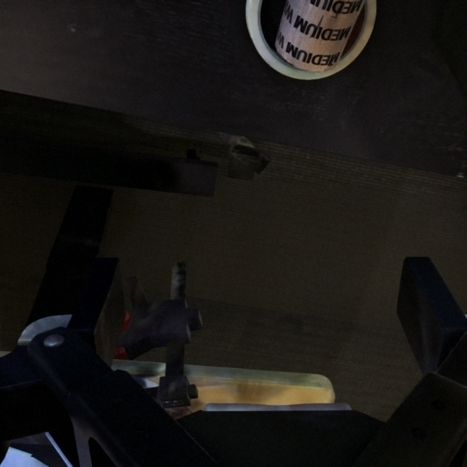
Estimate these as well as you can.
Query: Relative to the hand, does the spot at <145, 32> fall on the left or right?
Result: left
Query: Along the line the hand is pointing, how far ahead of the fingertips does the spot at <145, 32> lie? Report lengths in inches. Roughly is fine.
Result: 12 inches
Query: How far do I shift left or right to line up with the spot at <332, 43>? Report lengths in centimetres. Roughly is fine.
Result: 6 centimetres right
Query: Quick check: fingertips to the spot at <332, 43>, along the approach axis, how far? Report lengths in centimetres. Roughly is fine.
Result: 25 centimetres
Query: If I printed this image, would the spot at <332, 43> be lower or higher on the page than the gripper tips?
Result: higher
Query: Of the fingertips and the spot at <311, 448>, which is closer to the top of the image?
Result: the fingertips
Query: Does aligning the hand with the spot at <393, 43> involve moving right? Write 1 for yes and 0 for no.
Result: 1
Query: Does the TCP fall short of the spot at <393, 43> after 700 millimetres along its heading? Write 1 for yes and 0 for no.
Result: 0
